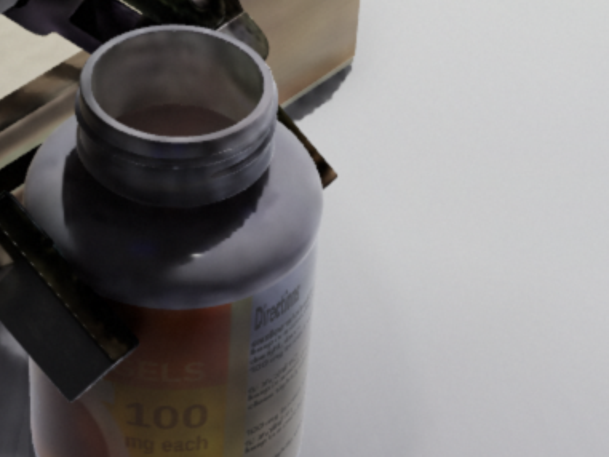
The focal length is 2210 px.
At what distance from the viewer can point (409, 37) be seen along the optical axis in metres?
0.620

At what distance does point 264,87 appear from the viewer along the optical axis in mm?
397

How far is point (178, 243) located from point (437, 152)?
20.2 cm

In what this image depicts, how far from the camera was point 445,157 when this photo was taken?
0.583 meters

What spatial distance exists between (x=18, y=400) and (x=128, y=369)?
11.0 centimetres

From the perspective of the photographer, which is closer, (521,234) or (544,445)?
(544,445)

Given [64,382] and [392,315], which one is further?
[392,315]

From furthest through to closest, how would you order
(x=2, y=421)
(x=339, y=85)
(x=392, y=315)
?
(x=339, y=85) → (x=392, y=315) → (x=2, y=421)

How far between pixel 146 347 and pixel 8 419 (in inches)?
4.45

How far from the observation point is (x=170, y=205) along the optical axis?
0.392 meters

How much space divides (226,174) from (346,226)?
0.565 ft

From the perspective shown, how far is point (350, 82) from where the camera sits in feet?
1.982

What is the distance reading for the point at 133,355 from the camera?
404 mm

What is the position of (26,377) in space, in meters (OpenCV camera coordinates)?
(-0.065, 0.035, 0.516)

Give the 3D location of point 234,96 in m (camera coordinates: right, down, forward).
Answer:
(-0.013, -0.025, 0.413)

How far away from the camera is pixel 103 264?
0.393 metres

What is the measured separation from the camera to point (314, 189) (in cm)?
41.1
